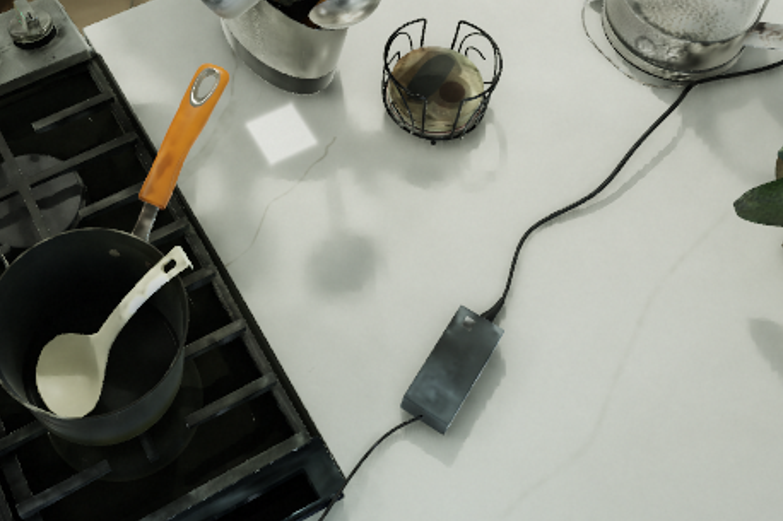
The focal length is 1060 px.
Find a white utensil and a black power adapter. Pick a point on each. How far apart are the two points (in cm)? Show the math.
White utensil: at (81, 374), depth ≈ 97.0 cm
Black power adapter: at (450, 356), depth ≈ 98.4 cm
Offset in the image plane ≈ 33.9 cm
Depth offset = 98.4 - 97.0 = 1.4 cm
Distance = √(offset in the image plane² + depth offset²) = √(33.9² + 1.4²) = 33.9 cm
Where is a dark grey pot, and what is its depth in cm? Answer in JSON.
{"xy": [74, 279], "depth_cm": 98.8}
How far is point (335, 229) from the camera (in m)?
1.093
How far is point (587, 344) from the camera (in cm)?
102.3
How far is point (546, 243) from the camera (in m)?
1.082
